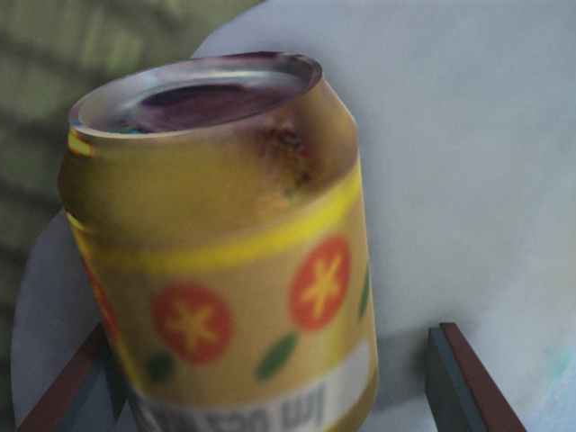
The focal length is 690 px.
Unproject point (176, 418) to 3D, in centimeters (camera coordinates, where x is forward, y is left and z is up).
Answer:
(15.4, 2.5, -4.5)

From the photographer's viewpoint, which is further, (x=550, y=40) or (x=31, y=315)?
(x=31, y=315)

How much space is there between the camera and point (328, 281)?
14.4cm

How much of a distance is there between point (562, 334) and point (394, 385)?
0.05 metres

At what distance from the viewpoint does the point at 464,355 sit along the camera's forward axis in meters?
0.16

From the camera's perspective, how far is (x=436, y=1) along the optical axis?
157 millimetres

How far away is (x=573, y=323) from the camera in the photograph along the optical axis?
0.639 ft

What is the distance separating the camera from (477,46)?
15.9cm

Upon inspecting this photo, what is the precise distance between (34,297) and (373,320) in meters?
0.10

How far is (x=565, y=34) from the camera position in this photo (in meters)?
0.16

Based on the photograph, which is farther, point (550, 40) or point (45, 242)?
point (45, 242)

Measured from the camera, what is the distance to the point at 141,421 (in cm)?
16.6

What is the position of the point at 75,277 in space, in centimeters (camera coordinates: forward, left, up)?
(19.6, 6.0, -1.7)

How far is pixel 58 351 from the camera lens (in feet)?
0.67

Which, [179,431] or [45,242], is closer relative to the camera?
[179,431]

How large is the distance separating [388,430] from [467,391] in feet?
0.17

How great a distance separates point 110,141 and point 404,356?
10.2cm
